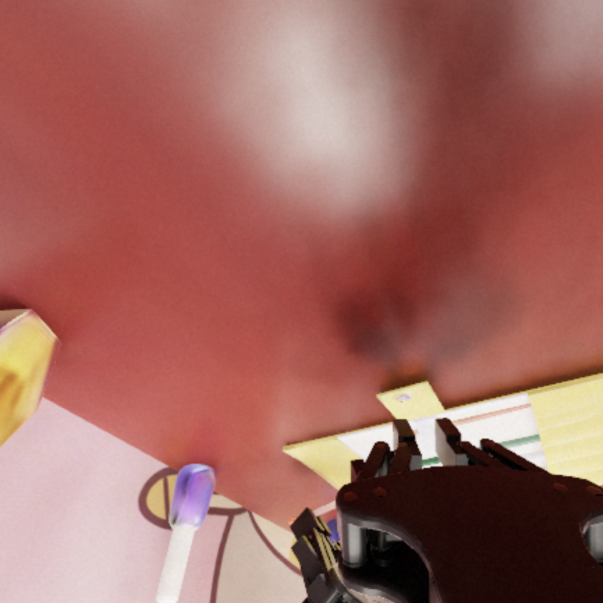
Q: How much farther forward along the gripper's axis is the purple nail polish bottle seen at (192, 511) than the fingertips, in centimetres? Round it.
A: That'd be 7 centimetres.
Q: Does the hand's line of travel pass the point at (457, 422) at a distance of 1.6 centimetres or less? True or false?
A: false
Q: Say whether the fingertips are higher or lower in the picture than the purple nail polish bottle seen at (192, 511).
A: In the picture, the fingertips appear higher than the purple nail polish bottle seen at (192, 511).
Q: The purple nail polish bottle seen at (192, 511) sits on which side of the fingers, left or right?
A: From what I can see, left.
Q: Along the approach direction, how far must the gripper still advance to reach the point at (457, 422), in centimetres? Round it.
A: 5 centimetres along the approach axis.
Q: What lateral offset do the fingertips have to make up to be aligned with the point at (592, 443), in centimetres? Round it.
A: Should be 14 centimetres right.
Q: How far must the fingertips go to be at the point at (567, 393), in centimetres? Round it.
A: My estimate: 10 centimetres.
